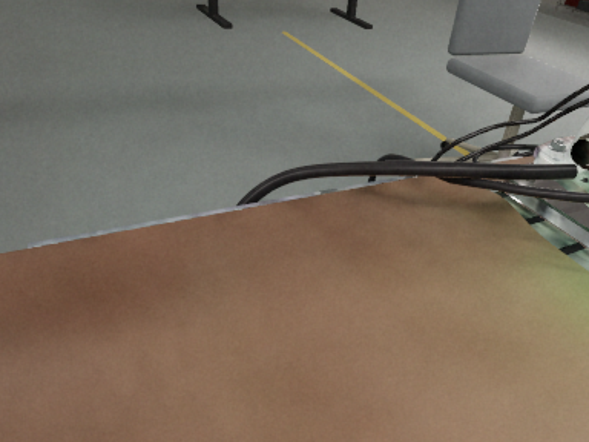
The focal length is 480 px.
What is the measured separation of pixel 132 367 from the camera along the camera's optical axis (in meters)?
0.23

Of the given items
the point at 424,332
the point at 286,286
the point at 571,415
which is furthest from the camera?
the point at 286,286

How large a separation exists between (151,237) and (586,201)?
0.873 feet

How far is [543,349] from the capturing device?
0.24 metres

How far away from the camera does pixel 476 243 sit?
0.32m

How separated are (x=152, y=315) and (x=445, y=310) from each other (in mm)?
159

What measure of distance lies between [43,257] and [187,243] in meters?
0.08

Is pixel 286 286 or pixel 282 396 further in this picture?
pixel 286 286

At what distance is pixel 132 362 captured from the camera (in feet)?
0.75

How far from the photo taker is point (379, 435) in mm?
200

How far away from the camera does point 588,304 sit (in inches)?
10.83

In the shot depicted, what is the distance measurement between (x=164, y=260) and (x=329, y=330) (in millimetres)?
108

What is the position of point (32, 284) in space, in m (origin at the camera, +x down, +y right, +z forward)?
(0.034, -0.134, 0.271)

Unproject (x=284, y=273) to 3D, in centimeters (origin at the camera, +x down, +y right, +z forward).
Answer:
(3.2, -0.4, 28.7)

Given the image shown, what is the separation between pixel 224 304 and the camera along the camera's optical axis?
264 millimetres

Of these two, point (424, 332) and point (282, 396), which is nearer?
point (282, 396)

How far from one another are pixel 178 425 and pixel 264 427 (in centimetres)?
3.5

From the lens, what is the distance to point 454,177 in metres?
0.31

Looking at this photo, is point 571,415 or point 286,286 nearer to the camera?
point 571,415

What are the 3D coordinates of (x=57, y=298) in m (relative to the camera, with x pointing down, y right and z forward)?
(0.041, -0.118, 0.263)

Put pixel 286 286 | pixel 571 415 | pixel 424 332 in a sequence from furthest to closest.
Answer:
pixel 286 286 > pixel 424 332 > pixel 571 415

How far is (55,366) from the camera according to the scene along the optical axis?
8.95 inches

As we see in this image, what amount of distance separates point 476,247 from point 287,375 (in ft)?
0.55
